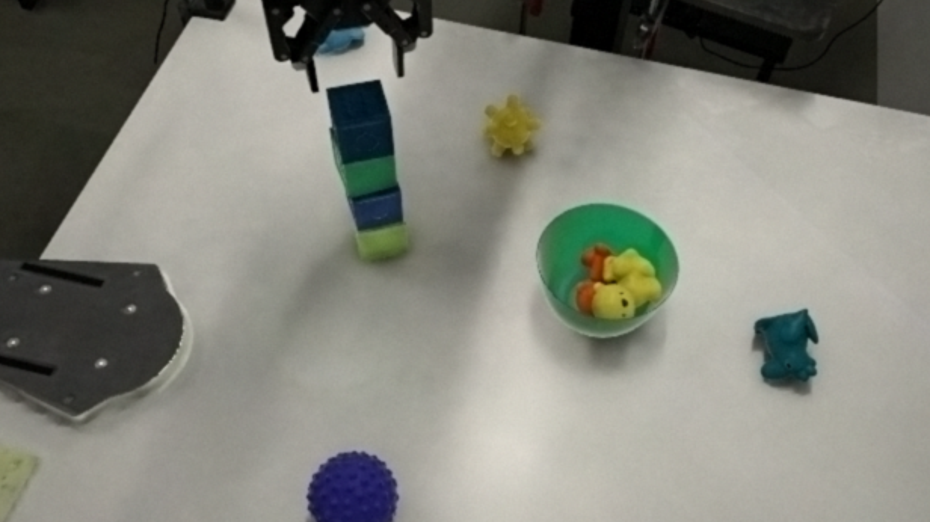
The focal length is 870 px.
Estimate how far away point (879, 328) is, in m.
0.989
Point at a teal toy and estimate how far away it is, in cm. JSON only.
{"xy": [790, 332], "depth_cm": 92.0}
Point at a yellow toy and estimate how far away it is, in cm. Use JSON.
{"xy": [627, 275], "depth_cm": 93.2}
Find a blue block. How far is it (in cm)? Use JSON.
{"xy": [372, 132], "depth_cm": 84.6}
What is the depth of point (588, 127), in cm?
113.3
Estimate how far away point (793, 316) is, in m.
0.929
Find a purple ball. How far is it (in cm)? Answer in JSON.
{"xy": [338, 506], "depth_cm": 77.3}
